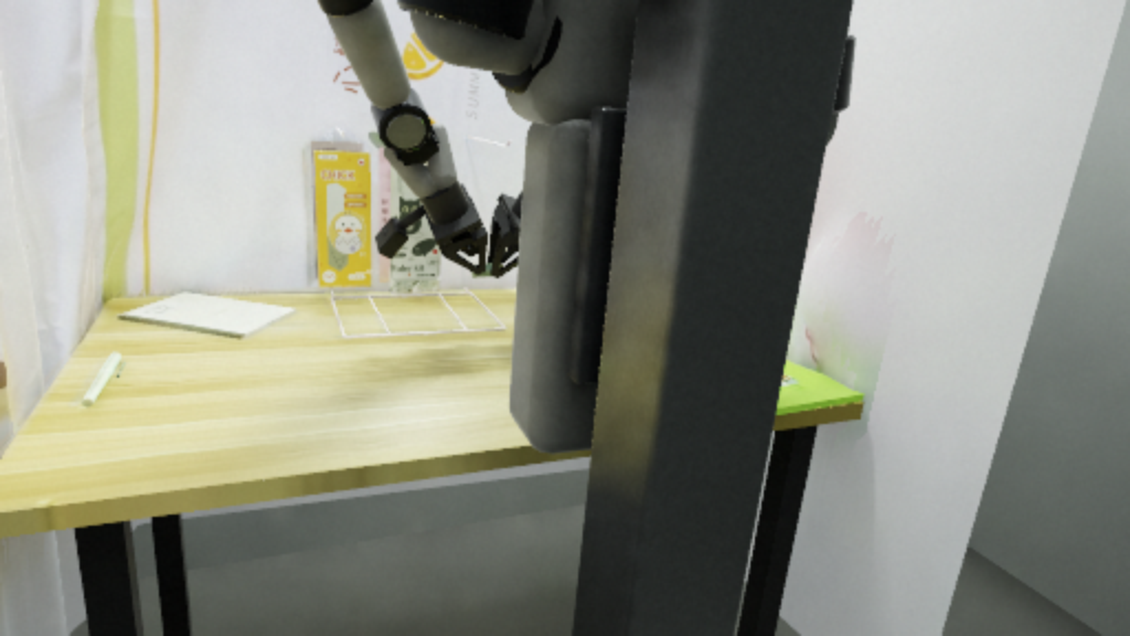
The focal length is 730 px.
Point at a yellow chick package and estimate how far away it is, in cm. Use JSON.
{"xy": [340, 168], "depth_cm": 108.6}
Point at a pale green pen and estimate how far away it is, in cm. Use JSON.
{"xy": [104, 372], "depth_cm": 88.3}
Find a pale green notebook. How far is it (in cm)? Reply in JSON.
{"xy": [164, 314], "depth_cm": 111.0}
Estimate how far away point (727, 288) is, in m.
0.478
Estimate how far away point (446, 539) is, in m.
1.858
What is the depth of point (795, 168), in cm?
46.8
